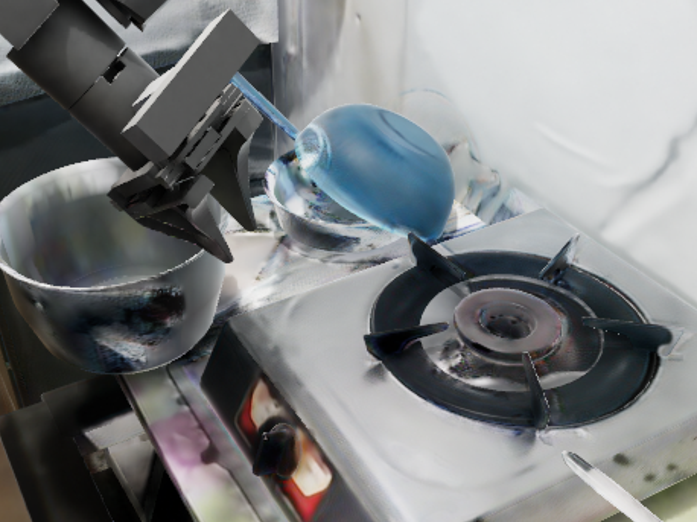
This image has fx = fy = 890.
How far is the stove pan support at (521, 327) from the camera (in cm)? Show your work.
Real size ≈ 21.6 cm
Endpoints: (406, 270), (645, 389)
Size in pixels = √((645 − 406)² + (389 − 270)²) = 267 px
Depth = focal length × real size / size in pixels = 890 × 21.6 / 267 = 72.0 cm
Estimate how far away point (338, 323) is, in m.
0.718
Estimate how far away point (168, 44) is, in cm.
117.8
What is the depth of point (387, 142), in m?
0.897
